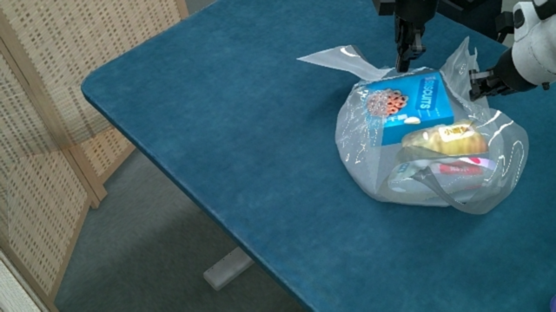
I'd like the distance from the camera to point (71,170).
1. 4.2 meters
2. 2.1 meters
2
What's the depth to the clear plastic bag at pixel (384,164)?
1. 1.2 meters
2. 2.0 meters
1
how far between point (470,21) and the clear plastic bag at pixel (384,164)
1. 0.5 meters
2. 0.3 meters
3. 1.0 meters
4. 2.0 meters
1
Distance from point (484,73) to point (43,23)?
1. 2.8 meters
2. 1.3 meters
2
